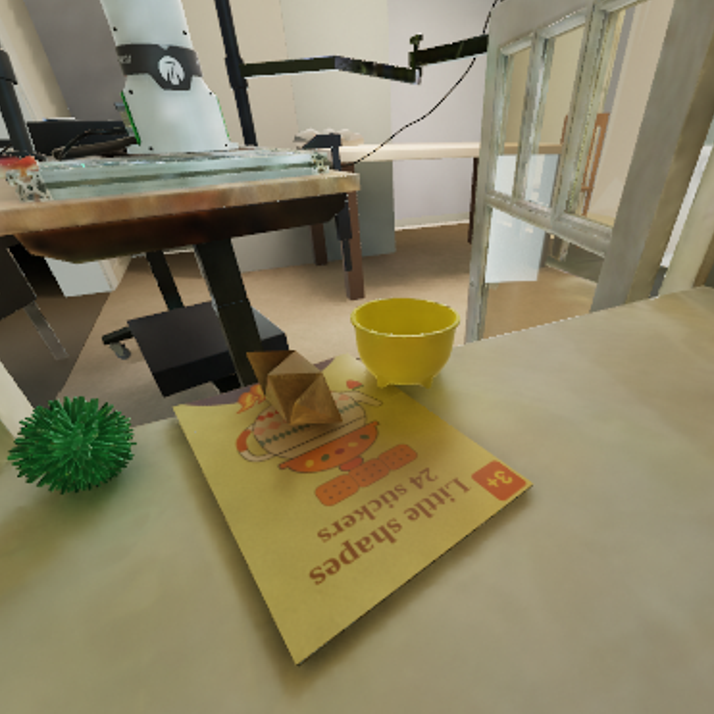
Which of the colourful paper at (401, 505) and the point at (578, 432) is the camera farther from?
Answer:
The point at (578, 432)
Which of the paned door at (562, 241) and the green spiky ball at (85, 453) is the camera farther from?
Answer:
The paned door
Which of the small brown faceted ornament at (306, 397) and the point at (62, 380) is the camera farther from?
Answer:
The point at (62, 380)
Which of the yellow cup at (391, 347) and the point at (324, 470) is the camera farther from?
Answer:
The yellow cup at (391, 347)
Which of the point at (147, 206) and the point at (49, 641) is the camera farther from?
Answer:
The point at (147, 206)
